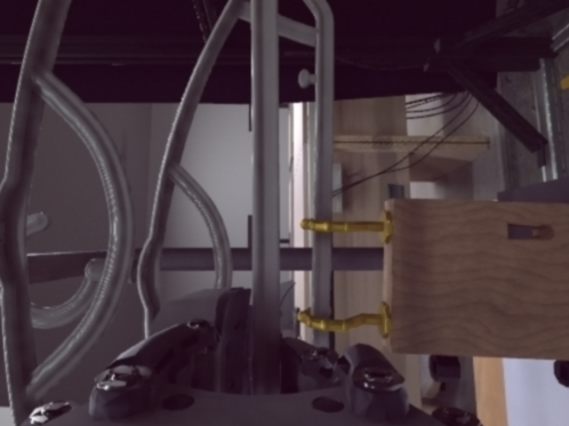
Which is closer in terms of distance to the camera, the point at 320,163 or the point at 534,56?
the point at 320,163

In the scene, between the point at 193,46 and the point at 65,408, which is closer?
the point at 65,408

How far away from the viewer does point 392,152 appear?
1498 mm

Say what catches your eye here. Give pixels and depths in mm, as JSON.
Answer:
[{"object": "wooden panel", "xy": [457, 257], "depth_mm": 201}, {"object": "cup hook", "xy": [366, 319], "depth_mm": 205}]

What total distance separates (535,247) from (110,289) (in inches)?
8.21

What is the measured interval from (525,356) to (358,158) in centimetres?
133.9

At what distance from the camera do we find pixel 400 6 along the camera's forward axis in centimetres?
126.1

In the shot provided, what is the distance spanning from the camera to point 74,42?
1.120 meters

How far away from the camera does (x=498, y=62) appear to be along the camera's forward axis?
1155 mm

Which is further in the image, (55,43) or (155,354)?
(55,43)

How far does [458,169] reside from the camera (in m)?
1.735

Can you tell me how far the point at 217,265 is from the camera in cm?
20.6

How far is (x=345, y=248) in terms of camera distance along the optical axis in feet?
1.061

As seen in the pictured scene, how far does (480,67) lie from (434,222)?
46.21 inches

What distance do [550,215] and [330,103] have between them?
0.438ft

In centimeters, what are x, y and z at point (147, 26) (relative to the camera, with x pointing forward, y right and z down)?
(121.6, -44.8, -61.1)

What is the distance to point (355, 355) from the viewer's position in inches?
2.86

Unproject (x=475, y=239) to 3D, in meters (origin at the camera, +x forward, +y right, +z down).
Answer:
(0.201, 0.103, 0.014)
